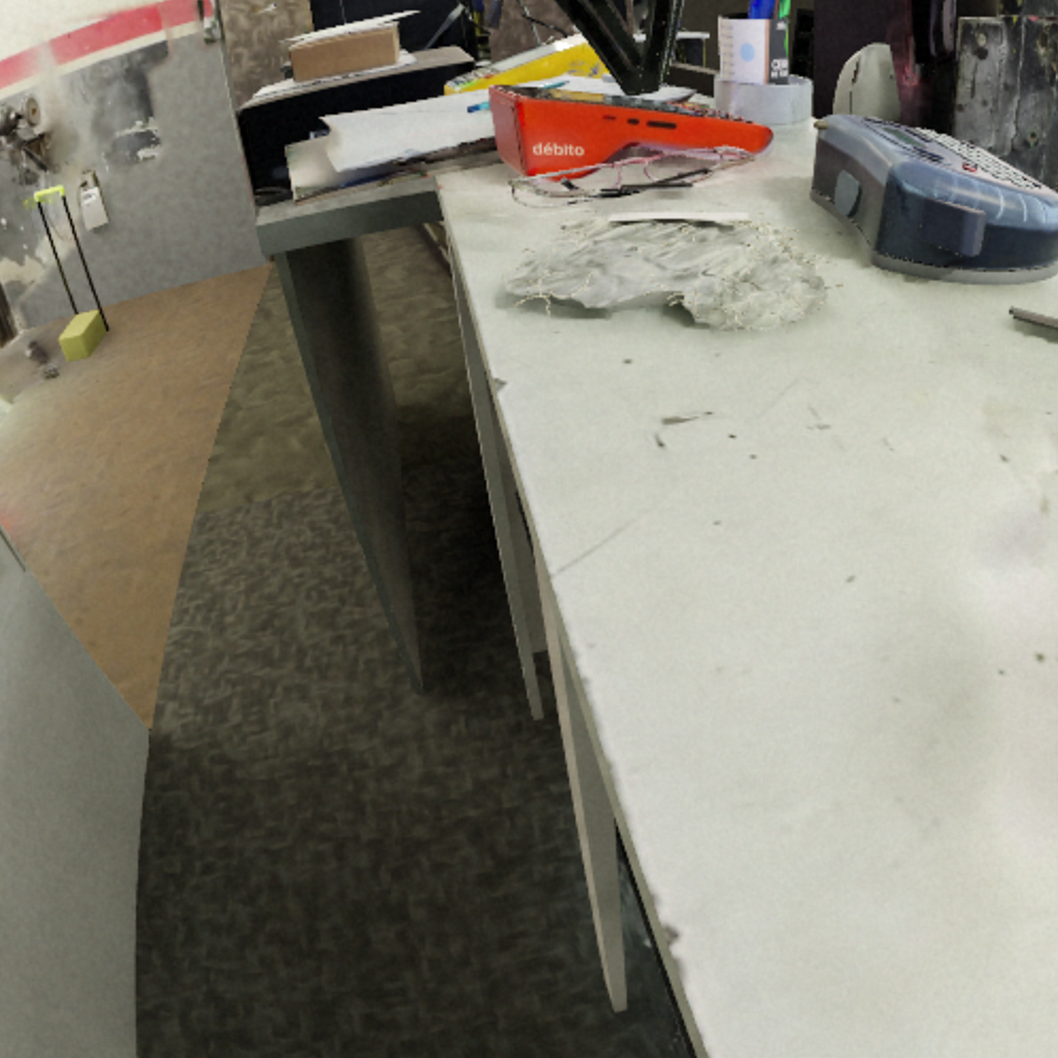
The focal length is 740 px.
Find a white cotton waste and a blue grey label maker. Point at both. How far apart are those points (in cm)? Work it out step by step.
White cotton waste: at (787, 287), depth ≈ 29.7 cm
Blue grey label maker: at (944, 226), depth ≈ 30.4 cm
Offset across the image ≈ 8.9 cm
Depth offset = 30.4 − 29.7 = 0.7 cm
Total distance = √(offset across the image² + depth offset²) = √(8.9² + 0.7²) = 8.9 cm
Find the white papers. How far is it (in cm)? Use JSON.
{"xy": [389, 134], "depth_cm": 55.4}
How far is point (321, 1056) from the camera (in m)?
0.90
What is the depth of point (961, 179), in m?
0.30
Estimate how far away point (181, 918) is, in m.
1.08
